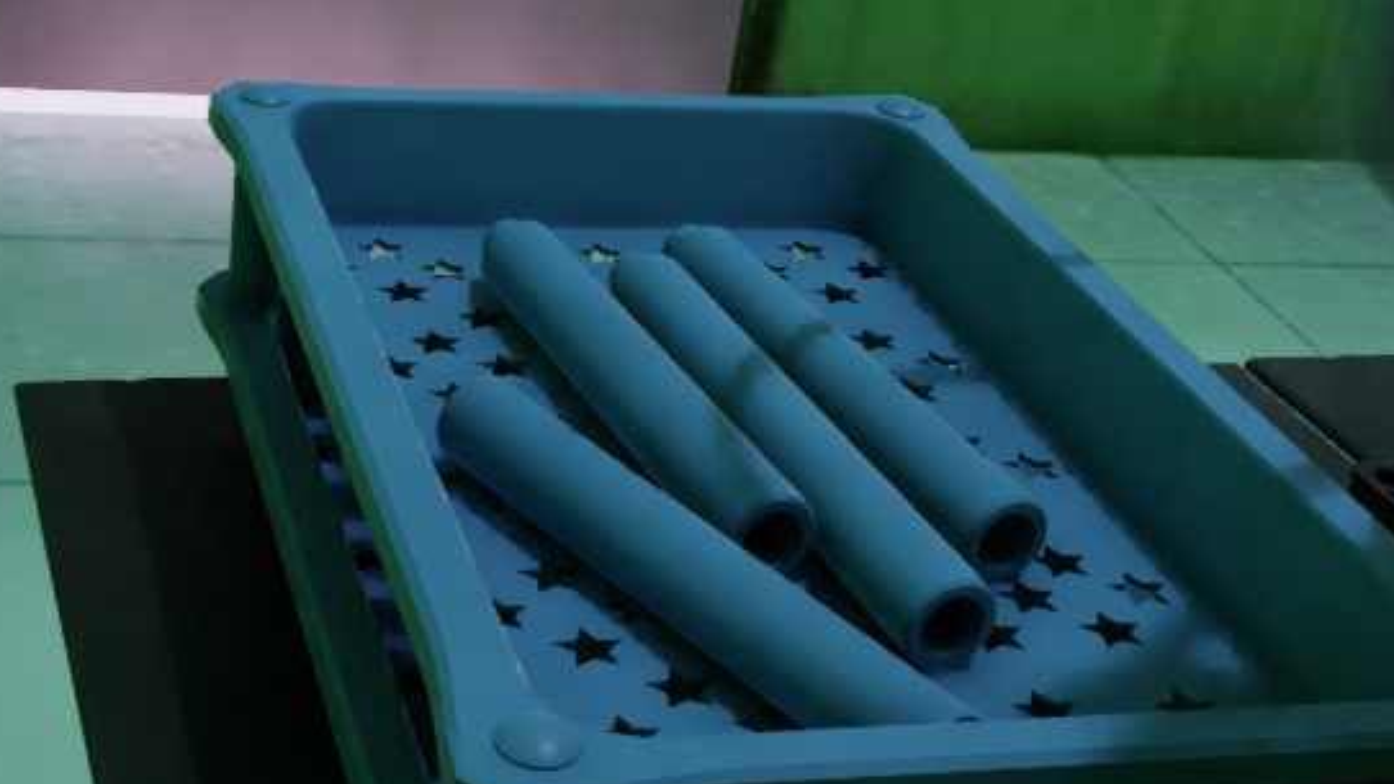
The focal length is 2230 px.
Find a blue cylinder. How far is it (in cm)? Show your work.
Location: (633, 520)
Opposite edges: (669, 624), (728, 539)
Span in the image = √((728 − 669)² + (624 − 539)²) = 103 px
Physical span ≈ 1.8 cm
Distance = focal length × physical span / span in the image = 2230 × 1.8 / 103 = 39.0 cm
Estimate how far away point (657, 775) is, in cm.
31.1
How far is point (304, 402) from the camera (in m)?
0.573
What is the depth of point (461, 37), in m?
2.160
